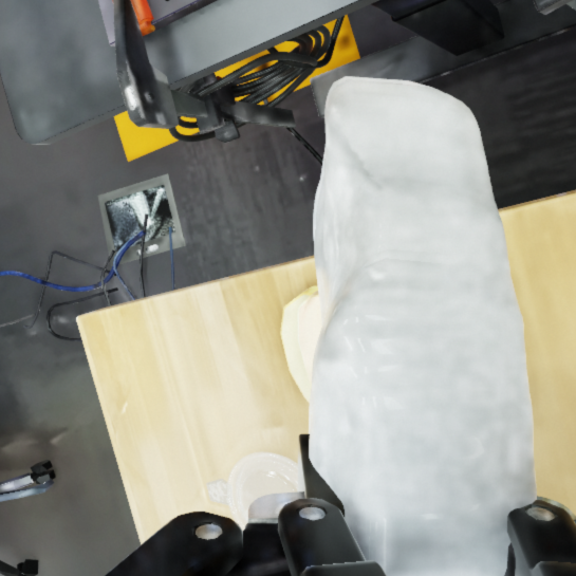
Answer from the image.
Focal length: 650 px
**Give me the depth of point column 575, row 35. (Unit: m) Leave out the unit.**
1.036

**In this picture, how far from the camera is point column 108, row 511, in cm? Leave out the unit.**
178.6

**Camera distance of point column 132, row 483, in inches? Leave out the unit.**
25.5

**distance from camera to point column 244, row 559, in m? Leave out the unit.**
0.116

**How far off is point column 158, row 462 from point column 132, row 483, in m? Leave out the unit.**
0.045

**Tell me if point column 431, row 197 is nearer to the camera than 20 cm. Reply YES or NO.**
YES.

